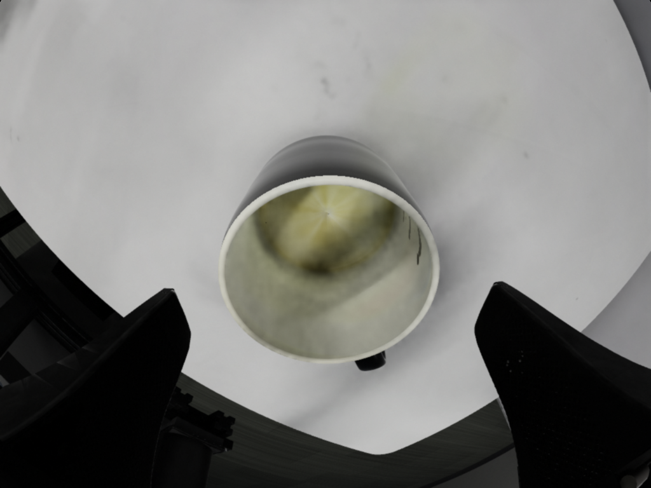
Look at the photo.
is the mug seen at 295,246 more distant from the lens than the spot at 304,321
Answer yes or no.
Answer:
yes
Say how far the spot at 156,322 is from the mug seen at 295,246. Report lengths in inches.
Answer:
4.8 inches
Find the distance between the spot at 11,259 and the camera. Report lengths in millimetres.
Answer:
244 millimetres
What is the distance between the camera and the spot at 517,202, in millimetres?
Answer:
178 millimetres
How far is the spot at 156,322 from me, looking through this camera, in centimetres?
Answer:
6.7 centimetres
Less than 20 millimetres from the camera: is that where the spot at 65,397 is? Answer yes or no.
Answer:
no
